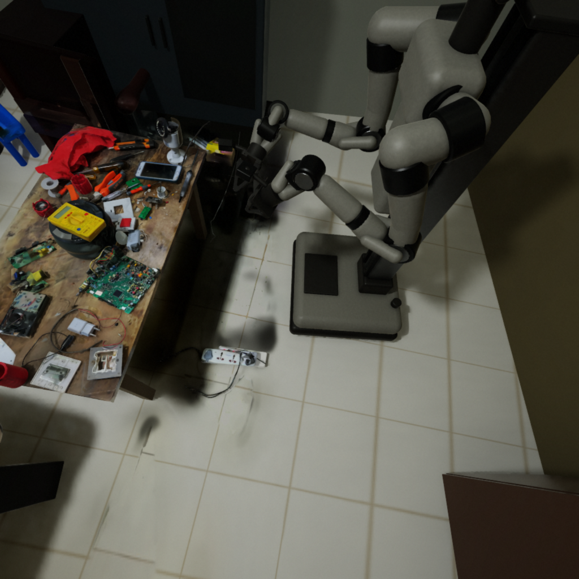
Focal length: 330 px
Prompt: What's the distance from my viewpoint to pixel (495,73)?
Response: 0.633 m.

Prompt: What's the distance from my viewpoint to the yellow multimeter at (94,225)?
Response: 0.949 m.

Prompt: What's the distance from my viewpoint to the black-yellow screwdriver at (117,165)?
Response: 1.184 m.

Prompt: What's the distance from my viewpoint to the red cloth at (96,139)?
Response: 1.210 m.

